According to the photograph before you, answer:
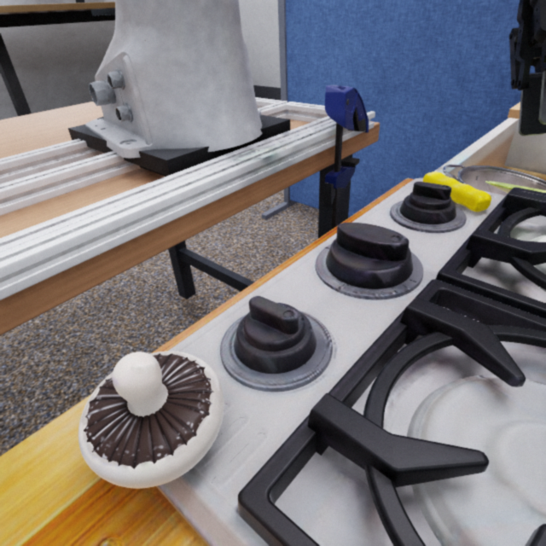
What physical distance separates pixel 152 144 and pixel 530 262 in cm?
32.2

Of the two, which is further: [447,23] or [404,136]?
[404,136]

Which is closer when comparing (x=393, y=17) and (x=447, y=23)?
(x=447, y=23)

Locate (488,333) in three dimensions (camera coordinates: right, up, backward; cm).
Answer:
(8.1, -2.3, -14.3)

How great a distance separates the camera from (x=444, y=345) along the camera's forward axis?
5.87 inches

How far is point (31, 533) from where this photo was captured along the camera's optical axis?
0.122 meters

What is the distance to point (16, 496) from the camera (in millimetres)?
132

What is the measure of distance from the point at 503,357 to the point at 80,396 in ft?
2.873

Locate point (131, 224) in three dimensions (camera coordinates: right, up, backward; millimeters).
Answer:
(-105, 36, -283)

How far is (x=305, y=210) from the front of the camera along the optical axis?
150.6cm

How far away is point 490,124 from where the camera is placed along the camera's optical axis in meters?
0.937

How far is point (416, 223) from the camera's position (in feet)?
0.821

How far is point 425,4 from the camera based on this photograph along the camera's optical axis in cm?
91.4

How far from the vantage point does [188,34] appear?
0.325m

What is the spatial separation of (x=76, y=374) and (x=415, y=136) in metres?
1.070

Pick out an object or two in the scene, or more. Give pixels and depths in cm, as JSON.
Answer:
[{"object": "stove knob", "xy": [382, 250], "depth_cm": 19.5}]

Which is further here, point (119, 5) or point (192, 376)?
point (119, 5)

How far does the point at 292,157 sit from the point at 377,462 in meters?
0.339
